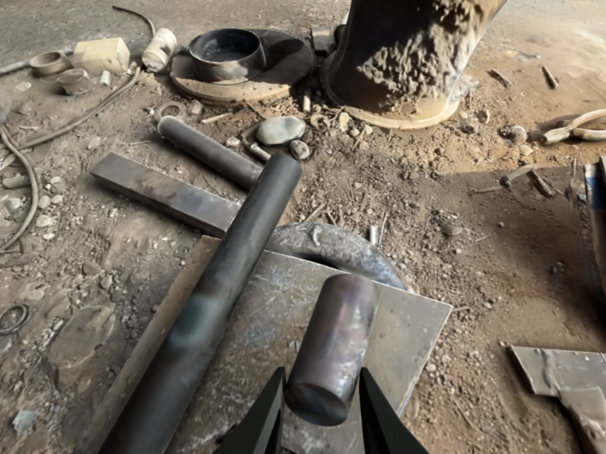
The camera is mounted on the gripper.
The steel bar @ (210,214) is at a depth of 31.3 centimetres.
The camera's distance to point (372,146) is greater than its distance to the dark metal pipe @ (259,217) by 21.4 centimetres.
By my estimate, the hatchet @ (539,366) is 22.2 centimetres from the camera.
In the comparison between the dark round rod @ (204,147) and point (36,364), the closer to the camera is point (36,364).
Point (36,364) and point (343,135) are 44.3 centimetres apart.
